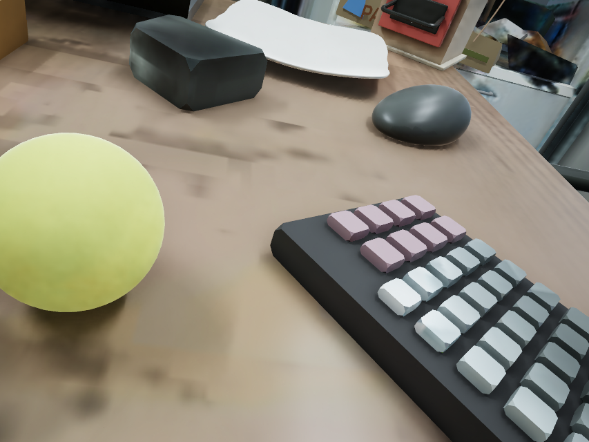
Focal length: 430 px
What would the dark grey computer mouse measure tip to tip in centimetres? Tell me briefly. Approximately 9.4 centimeters.
what is distance of the yellow green ball to the camera
Answer in centimetres. Tell me briefly. The camera is 12.9 centimeters from the yellow green ball.
For a 22 centimeters opening, is the dark grey block at 159,60 narrow enough? (yes/no) Yes
Next, the distance between the white plate at 265,23 and the dark grey block at 159,60. Answer in centimetres. Tell me briefly. Close to 28.2 centimeters.
